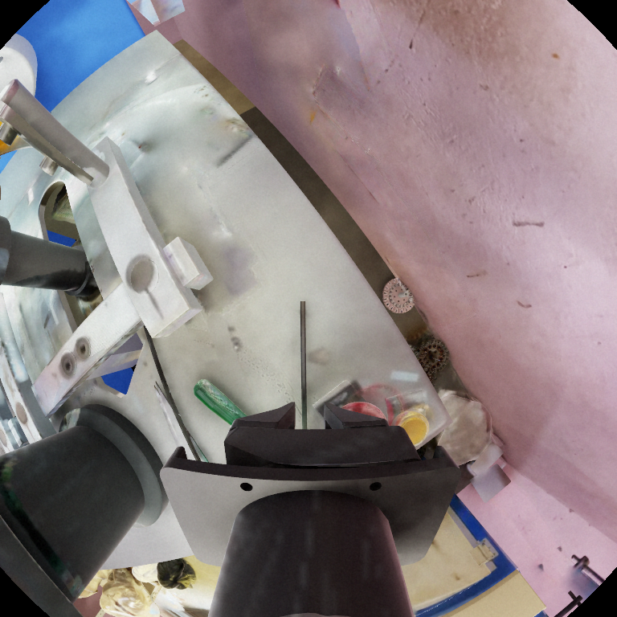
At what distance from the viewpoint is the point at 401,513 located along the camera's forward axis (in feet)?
0.245

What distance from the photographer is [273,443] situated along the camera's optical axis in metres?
0.092

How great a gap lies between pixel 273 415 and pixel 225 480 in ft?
0.157

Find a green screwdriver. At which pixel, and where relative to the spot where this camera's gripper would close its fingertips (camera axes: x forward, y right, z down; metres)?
[228,407], offset (0.002, -0.056, 0.001)

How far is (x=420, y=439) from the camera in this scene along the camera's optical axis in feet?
0.587

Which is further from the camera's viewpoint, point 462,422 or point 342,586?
point 462,422

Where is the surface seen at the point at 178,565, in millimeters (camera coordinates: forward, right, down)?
(918, -703, 1395)

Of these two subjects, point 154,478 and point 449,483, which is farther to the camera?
point 154,478

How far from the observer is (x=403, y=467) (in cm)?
7.5

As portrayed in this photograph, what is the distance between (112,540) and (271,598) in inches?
6.89

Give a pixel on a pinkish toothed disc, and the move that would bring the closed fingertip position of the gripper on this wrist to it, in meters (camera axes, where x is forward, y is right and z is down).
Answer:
[391, 287], offset (0.790, 0.299, -0.145)

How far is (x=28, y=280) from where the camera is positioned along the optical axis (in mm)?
135

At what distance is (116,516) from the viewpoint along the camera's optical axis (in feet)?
0.394

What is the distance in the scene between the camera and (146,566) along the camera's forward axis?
86.7cm

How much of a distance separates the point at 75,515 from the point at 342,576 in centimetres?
16.5

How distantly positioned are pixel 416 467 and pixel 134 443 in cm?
20.6

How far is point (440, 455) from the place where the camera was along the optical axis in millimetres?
79

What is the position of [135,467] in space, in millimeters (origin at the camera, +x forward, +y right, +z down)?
(165, -138, 127)

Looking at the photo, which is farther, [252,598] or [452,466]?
[452,466]
